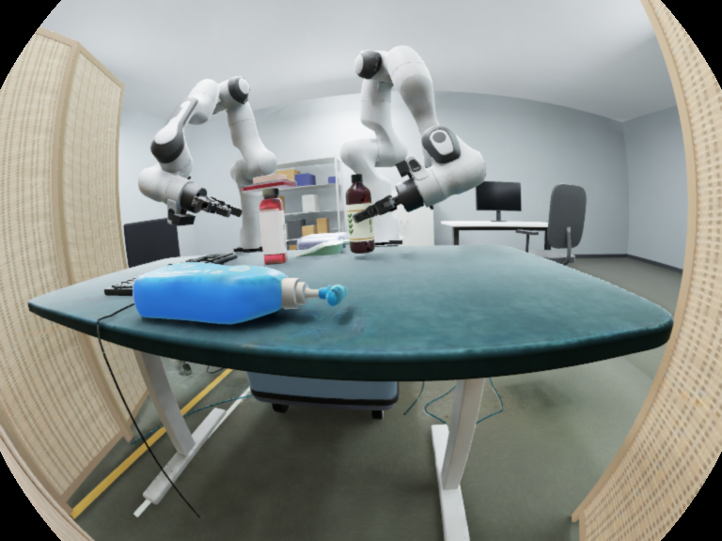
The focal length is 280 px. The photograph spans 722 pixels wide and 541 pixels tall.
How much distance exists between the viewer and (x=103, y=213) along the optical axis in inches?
34.49

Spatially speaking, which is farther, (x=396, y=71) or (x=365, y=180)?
(x=365, y=180)

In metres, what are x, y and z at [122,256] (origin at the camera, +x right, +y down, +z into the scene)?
(-1.214, -0.069, 1.053)

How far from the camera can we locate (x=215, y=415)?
1.043 m

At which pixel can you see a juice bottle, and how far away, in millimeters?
(271,222), 658 millimeters

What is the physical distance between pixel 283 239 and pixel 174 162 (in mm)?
385

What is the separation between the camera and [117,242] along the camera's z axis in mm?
1011

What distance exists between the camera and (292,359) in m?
0.229

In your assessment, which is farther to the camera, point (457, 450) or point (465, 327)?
point (457, 450)

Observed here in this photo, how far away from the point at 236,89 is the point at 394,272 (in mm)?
861

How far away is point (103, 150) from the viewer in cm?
81.6

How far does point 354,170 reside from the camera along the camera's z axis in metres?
0.955

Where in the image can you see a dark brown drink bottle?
(358, 242)

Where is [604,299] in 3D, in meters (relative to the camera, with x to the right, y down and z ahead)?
(0.333, 0.039, 0.278)

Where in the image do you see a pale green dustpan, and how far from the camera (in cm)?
[334, 247], 78.6 cm

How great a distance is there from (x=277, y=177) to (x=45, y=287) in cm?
93.2

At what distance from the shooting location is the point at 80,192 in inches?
26.84

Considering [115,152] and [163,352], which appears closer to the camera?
[163,352]

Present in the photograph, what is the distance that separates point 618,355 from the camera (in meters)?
0.188

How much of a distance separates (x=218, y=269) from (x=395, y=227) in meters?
0.760

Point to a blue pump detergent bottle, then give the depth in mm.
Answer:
[242, 302], 270 mm
